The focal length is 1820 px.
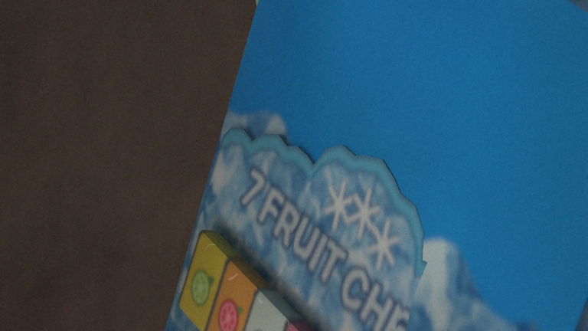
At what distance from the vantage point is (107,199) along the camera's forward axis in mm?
2557

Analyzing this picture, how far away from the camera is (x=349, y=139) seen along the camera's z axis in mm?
464

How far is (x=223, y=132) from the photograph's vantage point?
51.7 cm

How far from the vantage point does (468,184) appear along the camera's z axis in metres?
0.42

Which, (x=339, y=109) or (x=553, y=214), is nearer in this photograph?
(x=553, y=214)

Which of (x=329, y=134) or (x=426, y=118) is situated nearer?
(x=426, y=118)

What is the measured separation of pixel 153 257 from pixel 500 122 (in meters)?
2.04

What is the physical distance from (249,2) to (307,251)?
5.964 feet

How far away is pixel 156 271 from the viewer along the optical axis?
242.3cm

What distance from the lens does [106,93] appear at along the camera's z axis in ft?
8.48

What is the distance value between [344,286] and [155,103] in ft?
6.62

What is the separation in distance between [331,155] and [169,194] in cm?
195.0

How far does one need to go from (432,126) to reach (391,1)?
3.7cm

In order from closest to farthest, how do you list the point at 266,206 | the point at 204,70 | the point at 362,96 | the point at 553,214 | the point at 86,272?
1. the point at 553,214
2. the point at 362,96
3. the point at 266,206
4. the point at 204,70
5. the point at 86,272

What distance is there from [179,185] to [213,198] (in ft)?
6.16

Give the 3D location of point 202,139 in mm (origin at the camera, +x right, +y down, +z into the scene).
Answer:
(-118, -34, 2349)

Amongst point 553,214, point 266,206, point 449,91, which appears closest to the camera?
point 553,214

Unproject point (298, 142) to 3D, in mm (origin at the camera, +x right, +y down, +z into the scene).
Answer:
(1, -6, 484)

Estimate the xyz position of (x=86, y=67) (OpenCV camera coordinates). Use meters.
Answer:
(-0.303, -0.143, 2.646)

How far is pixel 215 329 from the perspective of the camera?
499 mm

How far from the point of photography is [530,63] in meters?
0.41

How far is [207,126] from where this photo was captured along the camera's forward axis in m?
2.34
